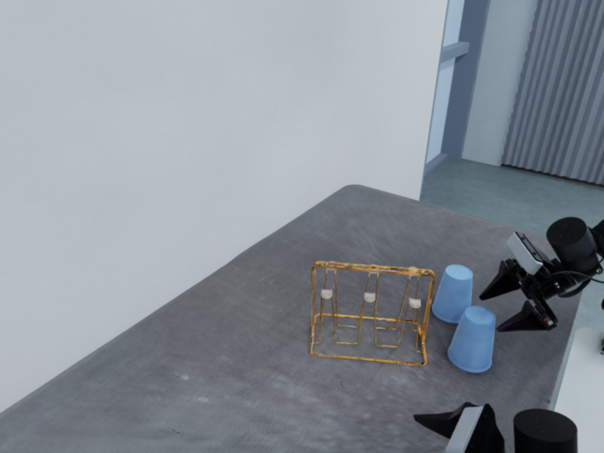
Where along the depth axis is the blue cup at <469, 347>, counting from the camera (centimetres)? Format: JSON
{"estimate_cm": 86.6}
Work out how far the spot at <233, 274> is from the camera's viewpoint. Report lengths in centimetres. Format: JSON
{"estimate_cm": 116.0}
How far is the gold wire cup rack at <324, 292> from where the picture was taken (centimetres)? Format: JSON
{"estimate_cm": 86.4}
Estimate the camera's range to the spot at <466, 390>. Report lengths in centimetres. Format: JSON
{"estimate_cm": 84.6}
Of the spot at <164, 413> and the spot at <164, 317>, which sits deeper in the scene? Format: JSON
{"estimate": "spot at <164, 317>"}
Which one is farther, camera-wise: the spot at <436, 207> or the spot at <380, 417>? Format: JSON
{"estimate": "spot at <436, 207>"}
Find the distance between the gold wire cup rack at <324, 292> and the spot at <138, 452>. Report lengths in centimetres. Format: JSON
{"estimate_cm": 40.2}
